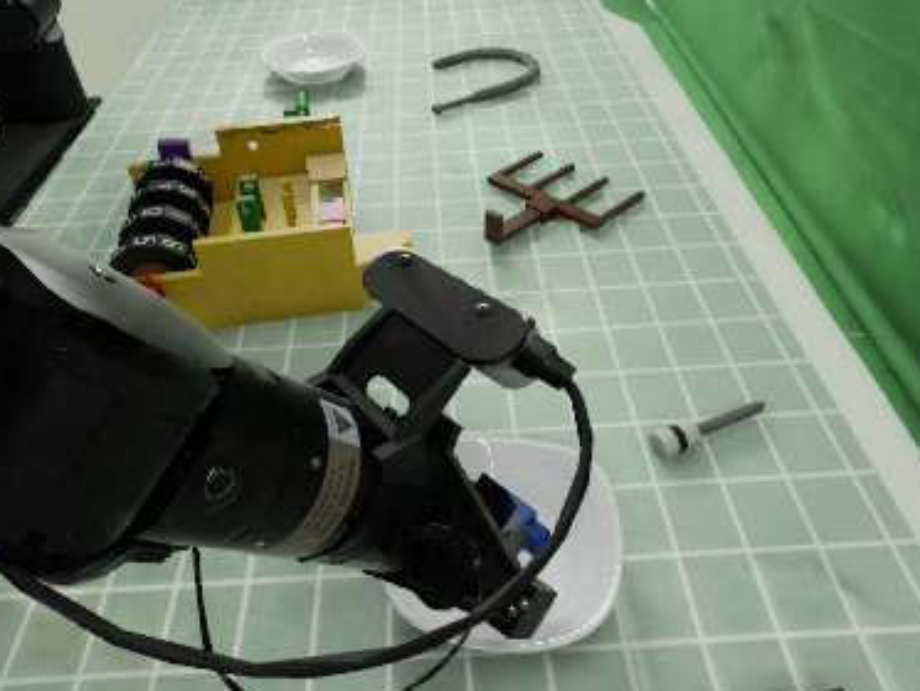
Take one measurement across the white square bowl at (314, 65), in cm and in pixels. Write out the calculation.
True size ≈ 12.3 cm
Opposite edges: (269, 67), (364, 52)
Size in pixels = sqrt((364 - 269)^2 + (67 - 52)^2) = 96 px
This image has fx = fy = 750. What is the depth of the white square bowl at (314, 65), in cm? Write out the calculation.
Distance = focal length * true size / size in pixels = 750 * 12.3 / 96 = 96.1 cm
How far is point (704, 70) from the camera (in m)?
0.878
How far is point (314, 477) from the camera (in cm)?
22.3
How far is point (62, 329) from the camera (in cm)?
16.0
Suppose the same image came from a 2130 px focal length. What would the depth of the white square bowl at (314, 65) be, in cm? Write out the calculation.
Distance = focal length * true size / size in pixels = 2130 * 12.3 / 96 = 272.9 cm
